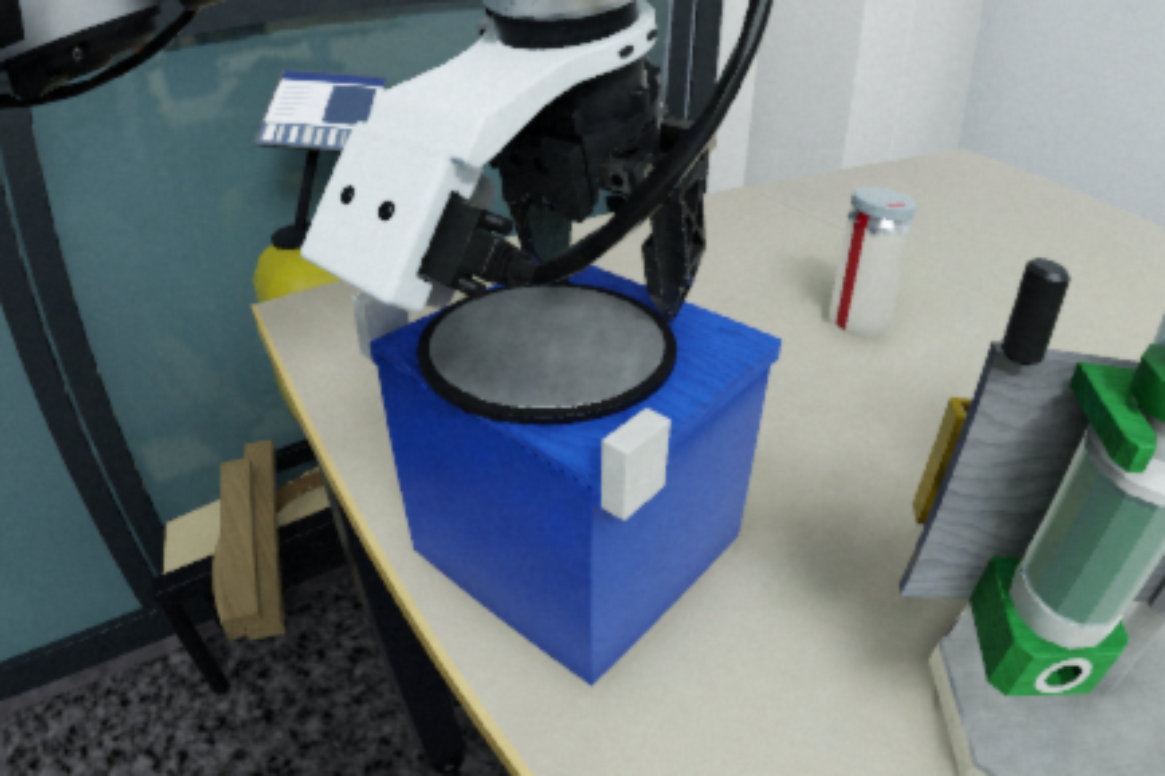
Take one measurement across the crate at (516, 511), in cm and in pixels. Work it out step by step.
Physical span ≈ 16.3 cm
Opposite edges: (400, 488), (746, 496)
Span in the image = √((746 - 400)² + (496 - 488)²) = 346 px
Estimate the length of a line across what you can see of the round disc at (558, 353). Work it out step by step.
Physical span ≈ 10.1 cm
Opposite edges: (416, 353), (675, 353)
Span in the image = 675 - 416 = 259 px
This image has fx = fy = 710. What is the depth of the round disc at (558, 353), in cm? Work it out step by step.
Depth = focal length × physical span / span in the image = 710 × 10.1 / 259 = 27.7 cm
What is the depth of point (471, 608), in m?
0.311
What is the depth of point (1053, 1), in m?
1.290
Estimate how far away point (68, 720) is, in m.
0.810
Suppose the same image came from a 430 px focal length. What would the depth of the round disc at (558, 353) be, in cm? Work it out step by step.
Depth = focal length × physical span / span in the image = 430 × 10.1 / 259 = 16.8 cm
